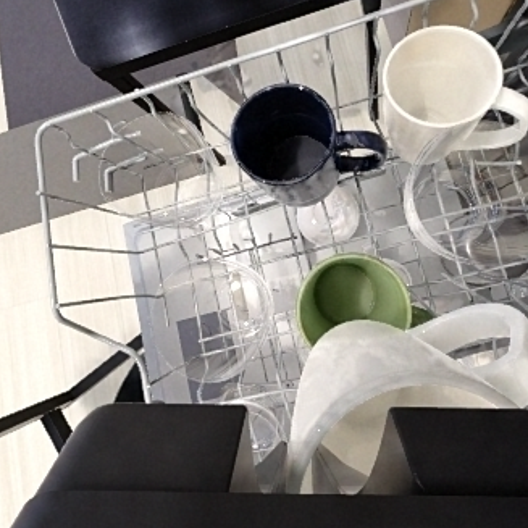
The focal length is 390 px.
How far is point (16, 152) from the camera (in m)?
1.152
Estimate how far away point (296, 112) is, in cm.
35.8
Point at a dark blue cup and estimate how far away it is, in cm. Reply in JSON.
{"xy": [288, 149], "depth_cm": 40.6}
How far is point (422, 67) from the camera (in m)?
0.337
